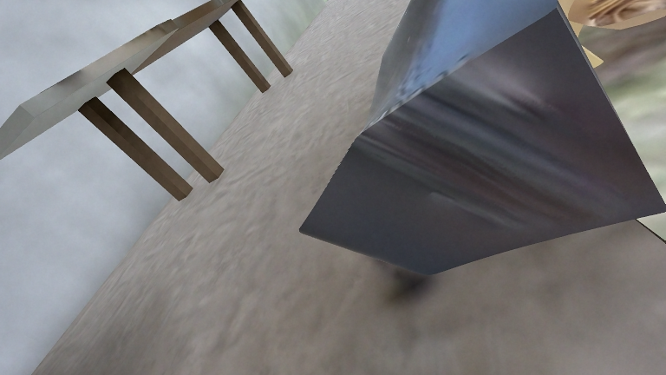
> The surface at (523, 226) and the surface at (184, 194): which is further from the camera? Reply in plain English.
It's the surface at (184, 194).
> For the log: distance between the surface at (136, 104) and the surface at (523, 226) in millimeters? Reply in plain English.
Approximately 922 millimeters.
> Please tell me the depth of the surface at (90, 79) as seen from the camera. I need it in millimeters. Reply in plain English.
I'd say 743 millimeters.
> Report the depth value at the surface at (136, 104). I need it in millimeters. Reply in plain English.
About 900 millimeters.
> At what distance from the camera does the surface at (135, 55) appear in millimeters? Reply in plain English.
844 millimeters.
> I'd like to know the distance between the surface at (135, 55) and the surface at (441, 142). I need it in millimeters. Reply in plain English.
Close to 869 millimeters.
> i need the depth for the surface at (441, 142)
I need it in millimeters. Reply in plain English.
Around 205 millimeters.
